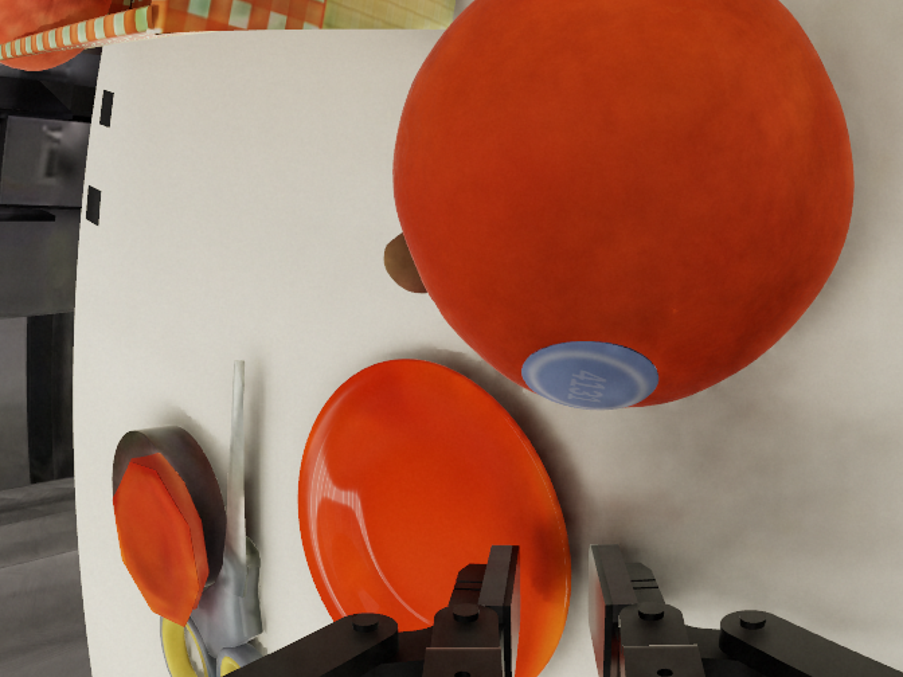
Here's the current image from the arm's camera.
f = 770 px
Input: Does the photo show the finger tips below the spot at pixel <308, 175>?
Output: Yes.
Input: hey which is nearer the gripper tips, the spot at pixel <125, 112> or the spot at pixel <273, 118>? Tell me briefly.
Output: the spot at pixel <273, 118>
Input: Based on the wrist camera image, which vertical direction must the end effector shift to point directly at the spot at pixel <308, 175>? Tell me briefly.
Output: Up, in the camera frame.
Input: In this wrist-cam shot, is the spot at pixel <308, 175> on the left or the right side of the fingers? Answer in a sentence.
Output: I'm going with left.
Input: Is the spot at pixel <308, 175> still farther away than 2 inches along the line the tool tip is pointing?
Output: yes
